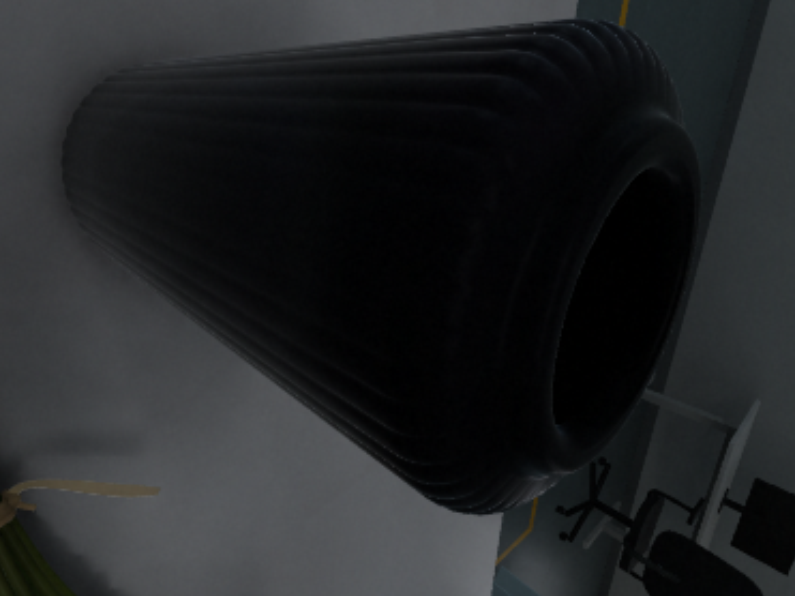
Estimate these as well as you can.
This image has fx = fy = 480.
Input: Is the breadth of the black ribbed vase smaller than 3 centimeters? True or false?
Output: false
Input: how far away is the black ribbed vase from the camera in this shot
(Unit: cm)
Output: 7.5 centimeters
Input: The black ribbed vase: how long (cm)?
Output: 12.3 centimeters
